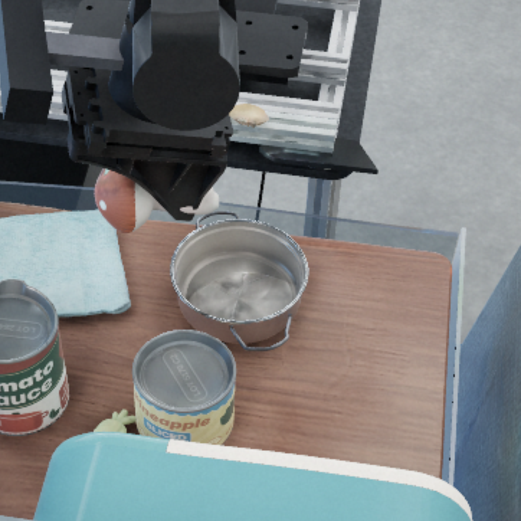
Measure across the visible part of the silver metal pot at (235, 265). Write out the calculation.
Real size ≈ 9.8 cm
Edge pixels: (171, 257), (300, 302)
Apparent size = √((300 − 171)² + (302 − 257)²) = 137 px
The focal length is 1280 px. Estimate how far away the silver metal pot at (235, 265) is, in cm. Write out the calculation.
Distance = focal length × real size ÷ apparent size = 1280 × 9.8 ÷ 137 = 91.6 cm
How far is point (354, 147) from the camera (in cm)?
105.6
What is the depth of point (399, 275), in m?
0.94
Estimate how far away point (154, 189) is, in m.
0.84
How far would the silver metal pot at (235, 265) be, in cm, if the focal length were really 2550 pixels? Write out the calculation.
Distance = focal length × real size ÷ apparent size = 2550 × 9.8 ÷ 137 = 182.4 cm
